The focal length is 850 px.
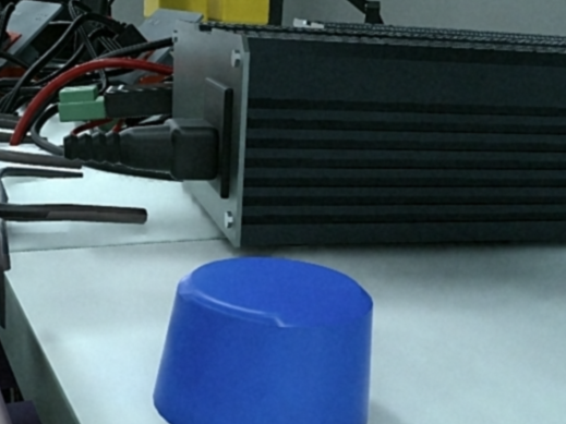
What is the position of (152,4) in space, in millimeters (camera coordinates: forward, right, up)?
(1192, -180, 284)

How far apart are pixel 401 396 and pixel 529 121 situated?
0.13 meters

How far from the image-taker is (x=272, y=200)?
24.5cm

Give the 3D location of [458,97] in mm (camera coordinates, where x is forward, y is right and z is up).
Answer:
(251, 51, 33)

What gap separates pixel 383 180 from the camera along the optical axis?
253 millimetres

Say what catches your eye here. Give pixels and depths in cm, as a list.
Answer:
- power supply (476, 153): 25.8 cm
- cables (14, 100): 45.4 cm
- small blue cup (259, 390): 13.7 cm

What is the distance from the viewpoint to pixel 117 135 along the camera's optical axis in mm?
250

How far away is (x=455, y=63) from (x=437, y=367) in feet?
0.35

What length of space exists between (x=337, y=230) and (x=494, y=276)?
0.154ft

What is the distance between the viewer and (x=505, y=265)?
254 mm

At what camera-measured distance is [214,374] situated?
0.14 m

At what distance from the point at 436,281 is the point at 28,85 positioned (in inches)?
12.24

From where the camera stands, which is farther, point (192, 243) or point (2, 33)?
point (2, 33)

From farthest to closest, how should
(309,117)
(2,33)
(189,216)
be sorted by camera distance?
(2,33) > (189,216) > (309,117)

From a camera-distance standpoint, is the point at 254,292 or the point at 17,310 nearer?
the point at 254,292

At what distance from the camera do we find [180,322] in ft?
0.48

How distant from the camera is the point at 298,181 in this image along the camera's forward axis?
0.807 feet

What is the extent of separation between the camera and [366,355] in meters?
0.15
